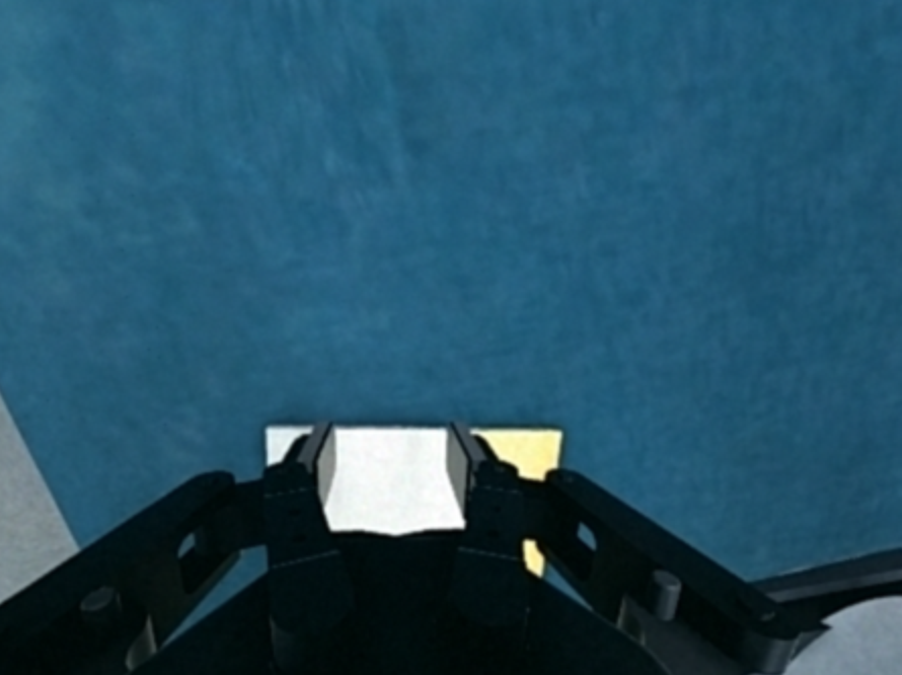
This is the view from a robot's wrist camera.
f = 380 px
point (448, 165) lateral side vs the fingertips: right
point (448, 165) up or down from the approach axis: up
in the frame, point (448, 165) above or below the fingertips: above
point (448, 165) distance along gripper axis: 2 inches
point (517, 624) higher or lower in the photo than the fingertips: lower
